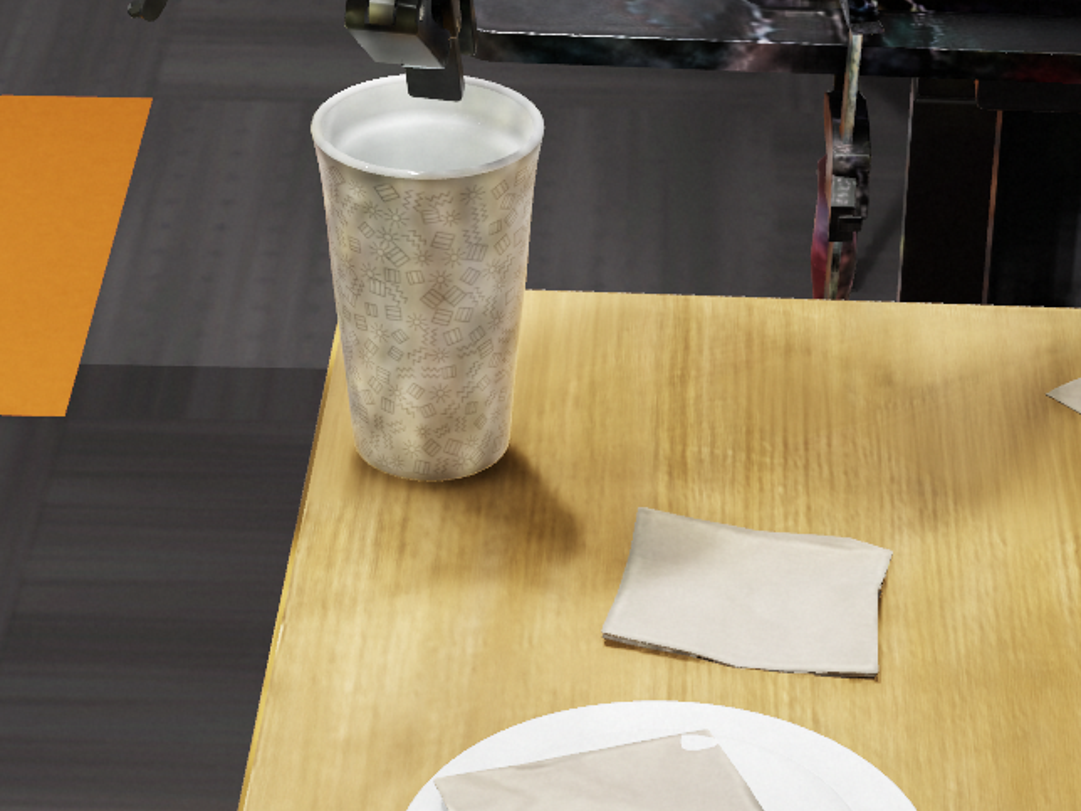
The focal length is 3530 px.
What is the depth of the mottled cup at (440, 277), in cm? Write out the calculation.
Physical size ≈ 7.6 cm
Endpoints: (332, 277), (525, 277)
Size in pixels = 525 − 332 = 193 px
Distance from the camera = focal length × physical size / size in pixels = 3530 × 7.6 / 193 = 139.0 cm
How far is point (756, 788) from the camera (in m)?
1.247
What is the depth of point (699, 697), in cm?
131.2
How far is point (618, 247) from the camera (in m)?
3.246
